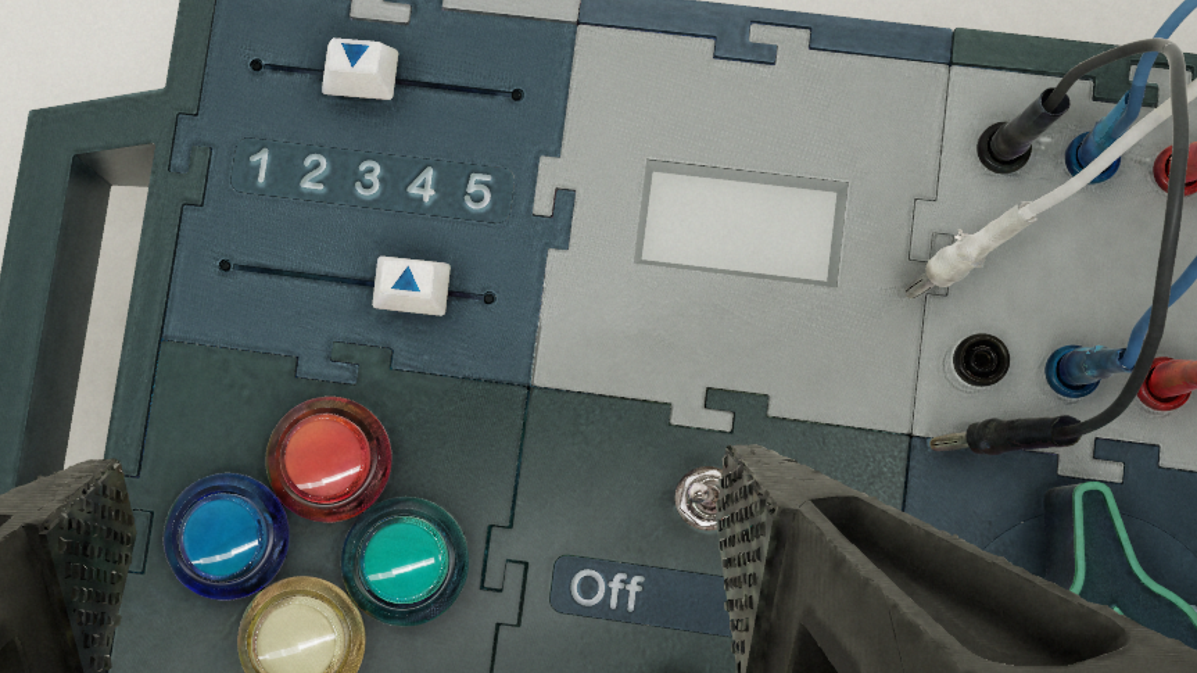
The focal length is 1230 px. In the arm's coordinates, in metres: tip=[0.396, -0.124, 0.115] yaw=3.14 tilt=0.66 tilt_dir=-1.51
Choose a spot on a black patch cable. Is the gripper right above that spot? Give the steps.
Black patch cable: pixel (1163, 300)
Going straight down, the gripper lands at: (493, 516)
Error right in the image: about 0.132 m
Error up in the image: about 0.039 m
Image right, in the arm's axes = (cos(yaw), sin(yaw)) = (cos(3.14), sin(3.14)) = (-1.000, 0.002)
Image up, in the arm's axes = (-sin(yaw), cos(yaw)) = (-0.002, -1.000)
Move = error right * image right + error up * image up = 0.132 * (-1.000, 0.002) + 0.039 * (-0.002, -1.000) = (-0.132, -0.039) m
Target = tip + move = (0.396, -0.124) + (-0.132, -0.039) = (0.264, -0.163) m
Length of the move = sqrt((-0.132)^2 + (-0.039)^2) = 0.138 m
Lined up (within 0.02 m)? 0.138 >= 0.02, so no
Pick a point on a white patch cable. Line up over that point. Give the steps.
White patch cable: pixel (1101, 161)
Going straight down, the gripper lands at: (493, 516)
Error right in the image: about 0.130 m
Error up in the image: about 0.072 m
Image right, in the arm's axes = (cos(yaw), sin(yaw)) = (cos(3.14), sin(3.14)) = (-1.000, 0.002)
Image up, in the arm's axes = (-sin(yaw), cos(yaw)) = (-0.002, -1.000)
Move = error right * image right + error up * image up = 0.130 * (-1.000, 0.002) + 0.072 * (-0.002, -1.000) = (-0.130, -0.072) m
Target = tip + move = (0.396, -0.124) + (-0.130, -0.072) = (0.266, -0.196) m
Length of the move = sqrt((-0.130)^2 + (-0.072)^2) = 0.149 m
Lined up before moving (within 0.02 m)? 0.149 >= 0.02, so no
